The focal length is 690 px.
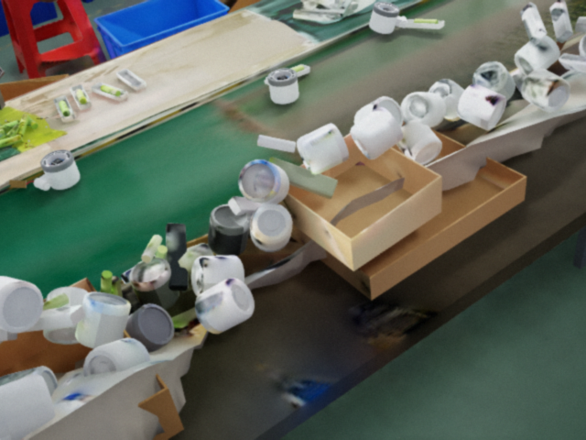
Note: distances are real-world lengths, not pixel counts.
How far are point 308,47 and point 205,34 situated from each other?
0.286 metres

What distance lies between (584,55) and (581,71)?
2.6 cm

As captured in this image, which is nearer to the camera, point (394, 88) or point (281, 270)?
point (281, 270)

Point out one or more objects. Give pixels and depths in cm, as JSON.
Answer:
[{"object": "white cylinder", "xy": [268, 183], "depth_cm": 91.1}]

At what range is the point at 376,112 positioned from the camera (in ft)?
3.227

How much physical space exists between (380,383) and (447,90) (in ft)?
2.665

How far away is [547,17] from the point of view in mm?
1520

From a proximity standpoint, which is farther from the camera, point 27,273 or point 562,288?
point 562,288

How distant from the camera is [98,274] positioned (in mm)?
1049

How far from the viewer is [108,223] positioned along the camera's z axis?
3.764ft

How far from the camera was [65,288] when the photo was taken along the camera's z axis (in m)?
0.858

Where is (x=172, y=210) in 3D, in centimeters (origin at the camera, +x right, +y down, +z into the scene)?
(-20.3, -1.6, 115.2)

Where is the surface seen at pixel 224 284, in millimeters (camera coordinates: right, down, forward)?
(-86, 81, 861)

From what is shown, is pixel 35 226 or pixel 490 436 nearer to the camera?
pixel 35 226

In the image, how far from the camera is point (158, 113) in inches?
55.08

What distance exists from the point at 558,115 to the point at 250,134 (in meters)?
0.541

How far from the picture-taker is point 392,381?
169.4cm

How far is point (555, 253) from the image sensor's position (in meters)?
1.963
